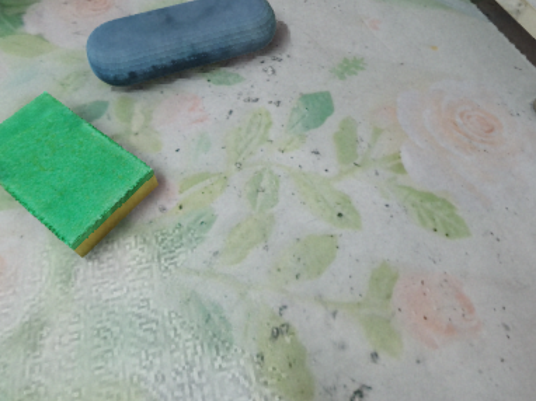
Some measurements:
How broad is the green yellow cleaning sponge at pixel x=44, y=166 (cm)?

About 6.8 cm

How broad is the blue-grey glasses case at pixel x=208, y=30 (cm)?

About 5.7 cm

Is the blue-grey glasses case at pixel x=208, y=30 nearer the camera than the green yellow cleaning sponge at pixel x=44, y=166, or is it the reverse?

The green yellow cleaning sponge

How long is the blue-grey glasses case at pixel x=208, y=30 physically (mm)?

About 154 mm

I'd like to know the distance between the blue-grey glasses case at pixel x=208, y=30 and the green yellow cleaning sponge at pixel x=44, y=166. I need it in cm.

About 15.8 cm

